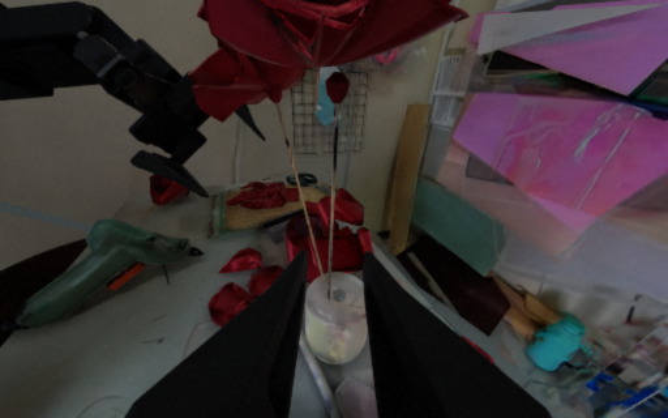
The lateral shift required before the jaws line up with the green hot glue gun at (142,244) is 8 in left.
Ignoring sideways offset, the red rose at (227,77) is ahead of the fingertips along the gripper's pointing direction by 3 in.
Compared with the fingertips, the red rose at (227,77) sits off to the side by 3 in left.
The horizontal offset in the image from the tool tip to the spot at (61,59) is 13 in left.
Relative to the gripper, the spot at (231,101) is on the left.
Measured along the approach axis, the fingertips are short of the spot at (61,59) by 10 in.
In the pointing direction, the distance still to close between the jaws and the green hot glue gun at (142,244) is 4 in.
